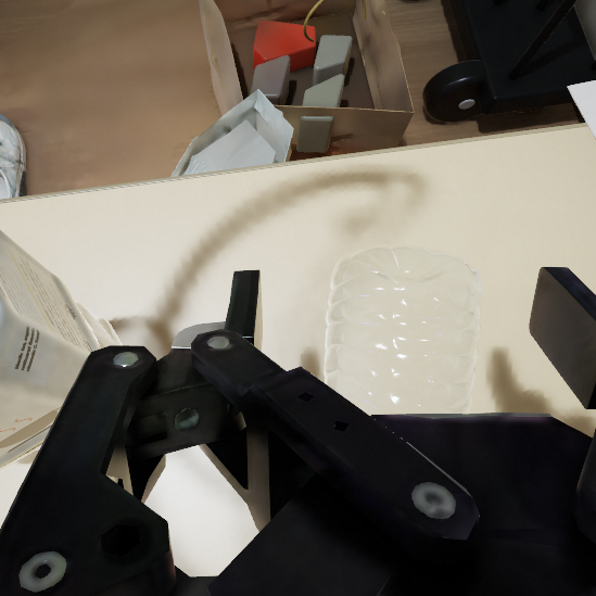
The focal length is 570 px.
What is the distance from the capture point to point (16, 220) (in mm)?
290

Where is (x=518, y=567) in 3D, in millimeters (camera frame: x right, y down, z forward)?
(28, 34, 74)

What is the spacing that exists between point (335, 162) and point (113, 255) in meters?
0.128

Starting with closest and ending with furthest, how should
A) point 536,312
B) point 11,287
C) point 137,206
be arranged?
point 11,287 < point 536,312 < point 137,206

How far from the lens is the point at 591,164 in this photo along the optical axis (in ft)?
1.030

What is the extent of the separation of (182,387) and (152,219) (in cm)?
19.6

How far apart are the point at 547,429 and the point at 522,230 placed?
223mm

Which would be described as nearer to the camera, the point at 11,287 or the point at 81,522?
the point at 81,522

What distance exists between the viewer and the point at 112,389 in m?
0.104

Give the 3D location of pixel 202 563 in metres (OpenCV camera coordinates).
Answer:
(-0.042, 0.116, 0.253)

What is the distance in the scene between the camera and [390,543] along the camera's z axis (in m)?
0.078

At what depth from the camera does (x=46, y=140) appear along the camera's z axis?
1.138m

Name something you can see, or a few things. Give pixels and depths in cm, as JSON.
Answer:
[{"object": "white shoe", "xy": [5, 146], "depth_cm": 105.7}, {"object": "grey block", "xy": [309, 139], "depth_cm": 89.3}]

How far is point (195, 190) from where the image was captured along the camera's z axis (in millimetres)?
299

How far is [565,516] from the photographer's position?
0.269ft

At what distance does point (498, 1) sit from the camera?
1076mm

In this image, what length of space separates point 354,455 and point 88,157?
1.177 metres

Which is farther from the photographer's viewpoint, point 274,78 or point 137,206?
point 274,78
